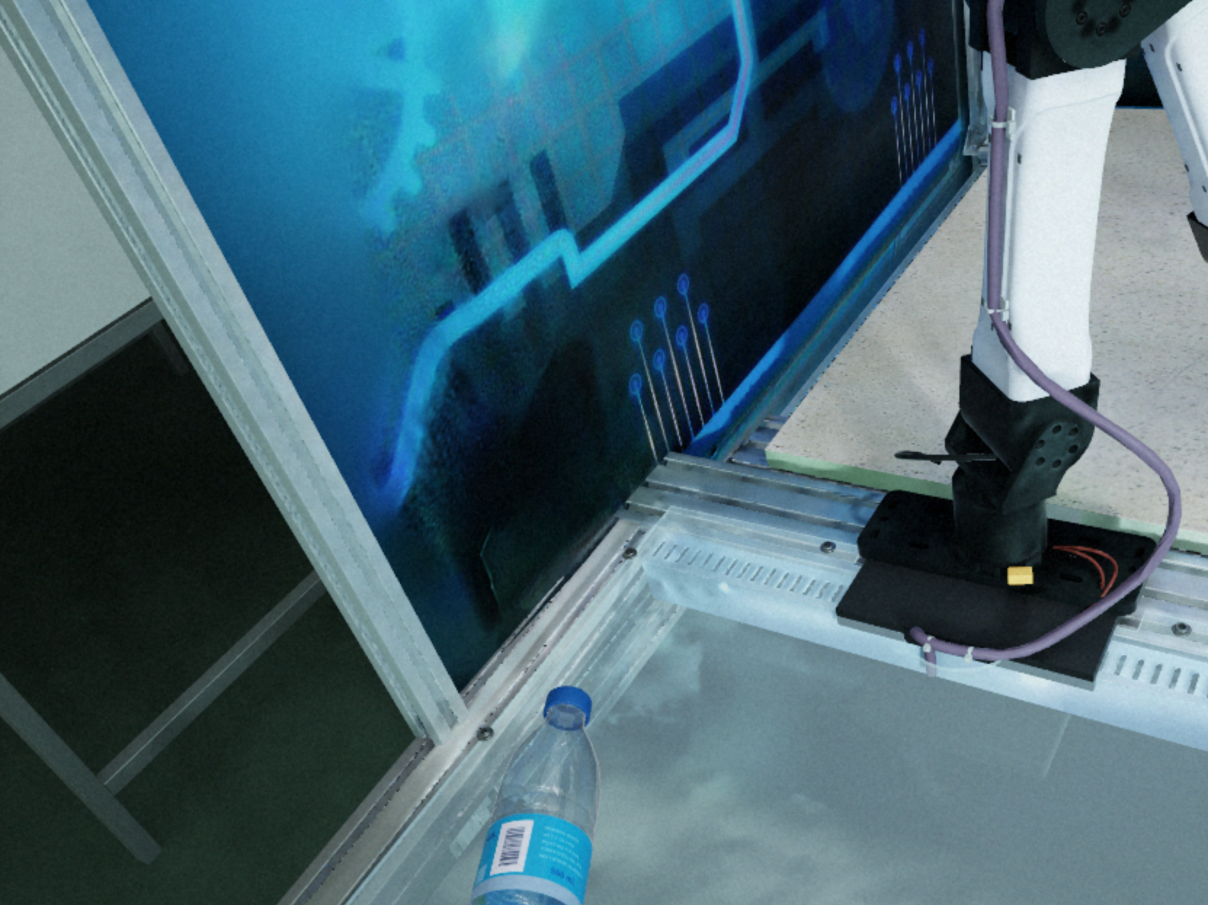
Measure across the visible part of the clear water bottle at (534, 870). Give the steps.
True span ≈ 6.1 cm
Opposite edges: (481, 858), (587, 883)
Apparent span = sqrt((587 - 481)^2 + (883 - 858)^2) = 109 px
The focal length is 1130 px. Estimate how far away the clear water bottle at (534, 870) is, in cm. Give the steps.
Depth = focal length * true span / apparent span = 1130 * 6.1 / 109 = 63.2 cm
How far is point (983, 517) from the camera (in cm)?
75.2
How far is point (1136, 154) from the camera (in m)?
1.242
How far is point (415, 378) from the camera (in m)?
0.714
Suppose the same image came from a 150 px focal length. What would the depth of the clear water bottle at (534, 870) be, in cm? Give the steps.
Depth = focal length * true span / apparent span = 150 * 6.1 / 109 = 8.4 cm
